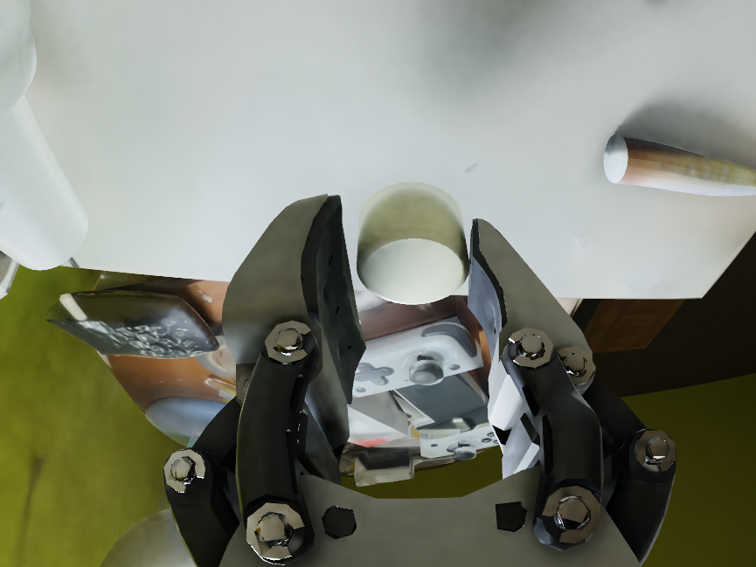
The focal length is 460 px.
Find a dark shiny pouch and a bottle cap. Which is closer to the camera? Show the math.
Dark shiny pouch: at (154, 332), depth ≈ 23.2 cm
Bottle cap: at (426, 244), depth ≈ 11.4 cm
Comparison: 11.4 < 23.2
Closer to the camera: bottle cap
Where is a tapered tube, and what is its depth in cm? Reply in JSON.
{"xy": [702, 174], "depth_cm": 14.4}
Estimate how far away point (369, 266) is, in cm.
12.0
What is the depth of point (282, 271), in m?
0.084
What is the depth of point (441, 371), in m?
0.239
